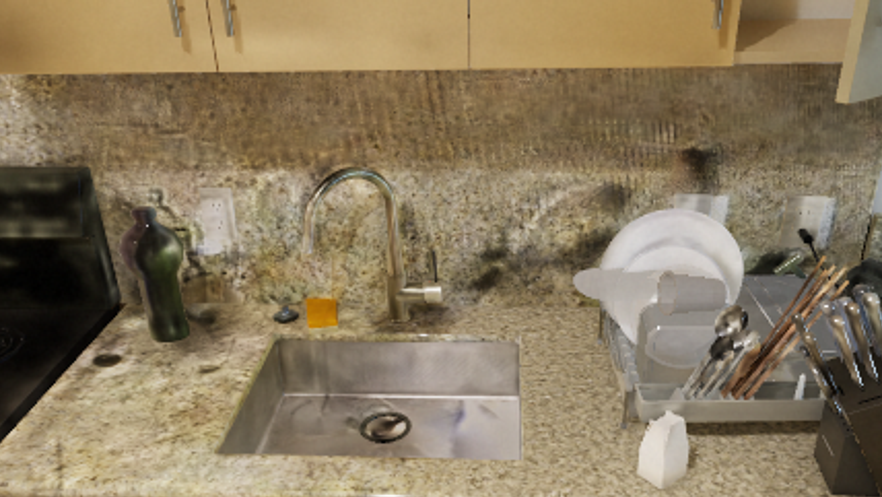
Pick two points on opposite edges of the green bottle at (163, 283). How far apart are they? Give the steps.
True size ≈ 28.7 cm
Endpoints: (136, 208), (184, 338)
Apparent size = √((184 − 136)² + (338 − 208)²) = 139 px
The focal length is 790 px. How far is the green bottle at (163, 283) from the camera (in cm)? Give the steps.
Depth = focal length × true size ÷ apparent size = 790 × 28.7 ÷ 139 = 163.1 cm
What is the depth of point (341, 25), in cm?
119.8
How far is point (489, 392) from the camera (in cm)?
169.4
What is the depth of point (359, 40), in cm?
120.6
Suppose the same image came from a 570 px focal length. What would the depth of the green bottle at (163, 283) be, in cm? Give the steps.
Depth = focal length × true size ÷ apparent size = 570 × 28.7 ÷ 139 = 117.7 cm
